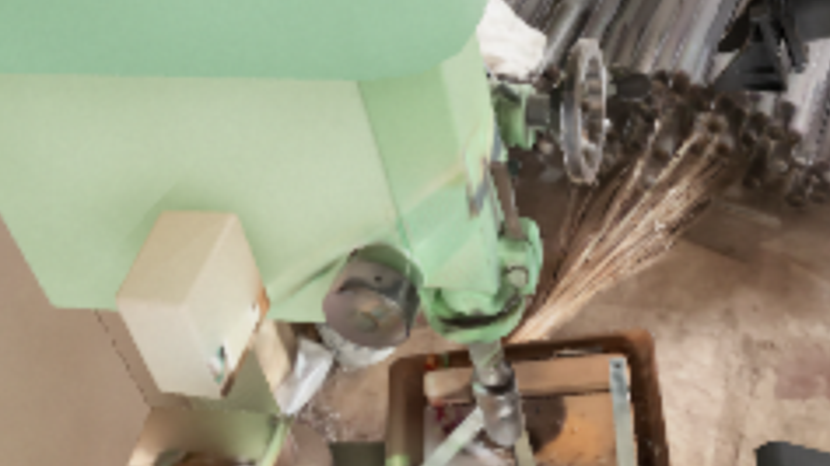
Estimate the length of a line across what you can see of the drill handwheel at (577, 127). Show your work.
Real size ≈ 13.2 cm
Endpoints: (577, 38), (577, 182)
Size in pixels = 182 - 38 = 144 px
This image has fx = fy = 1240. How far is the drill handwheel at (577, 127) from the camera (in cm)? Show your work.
Depth = focal length × real size / size in pixels = 1240 × 13.2 / 144 = 113.7 cm
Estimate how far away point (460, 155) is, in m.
1.02
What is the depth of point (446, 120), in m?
0.99
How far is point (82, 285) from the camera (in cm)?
125.9
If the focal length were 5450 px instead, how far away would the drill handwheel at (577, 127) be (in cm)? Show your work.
Depth = focal length × real size / size in pixels = 5450 × 13.2 / 144 = 499.6 cm
